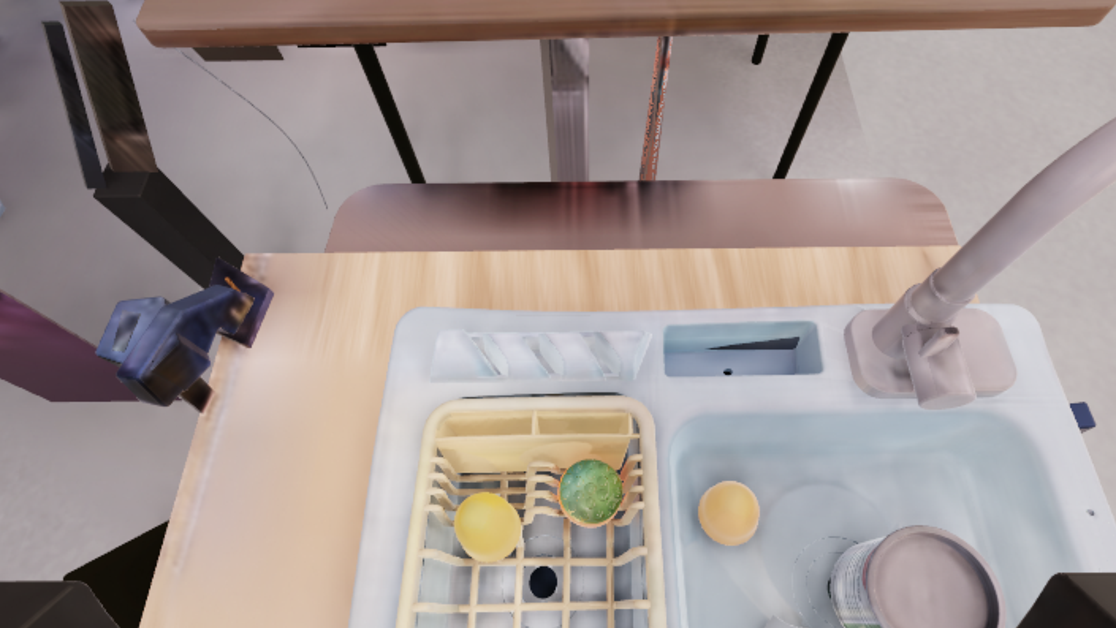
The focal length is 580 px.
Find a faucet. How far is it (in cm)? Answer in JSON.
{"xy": [948, 388], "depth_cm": 27.8}
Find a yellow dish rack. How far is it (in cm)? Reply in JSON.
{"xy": [570, 438], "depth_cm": 31.8}
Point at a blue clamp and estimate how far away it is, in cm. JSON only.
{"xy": [144, 350], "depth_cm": 35.9}
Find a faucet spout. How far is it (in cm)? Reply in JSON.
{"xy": [990, 250], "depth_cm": 24.4}
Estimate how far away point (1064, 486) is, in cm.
30.9
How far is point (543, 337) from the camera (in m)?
0.331
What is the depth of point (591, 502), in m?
0.294
